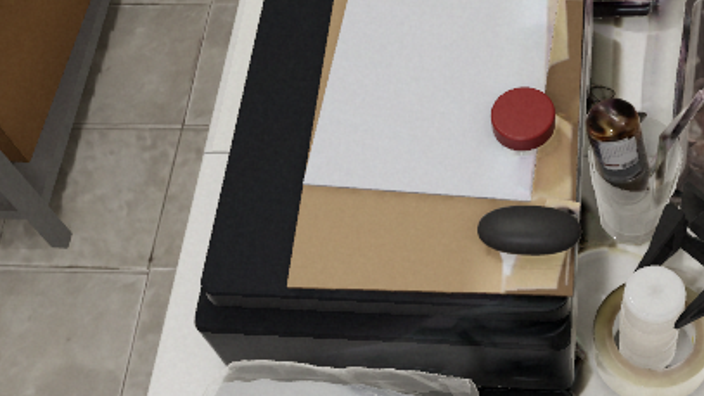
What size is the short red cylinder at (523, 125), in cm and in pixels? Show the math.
Physical size ≈ 6.1 cm
Edges: (523, 86), (523, 150)
Size in pixels = 150 − 86 = 64 px
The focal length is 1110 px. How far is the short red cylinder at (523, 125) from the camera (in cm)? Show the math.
Depth = focal length × physical size ÷ size in pixels = 1110 × 6.1 ÷ 64 = 105.8 cm
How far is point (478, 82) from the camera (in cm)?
104.9
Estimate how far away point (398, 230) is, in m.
0.99
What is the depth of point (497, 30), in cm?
107.4
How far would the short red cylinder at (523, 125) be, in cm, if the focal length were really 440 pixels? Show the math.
Depth = focal length × physical size ÷ size in pixels = 440 × 6.1 ÷ 64 = 41.9 cm
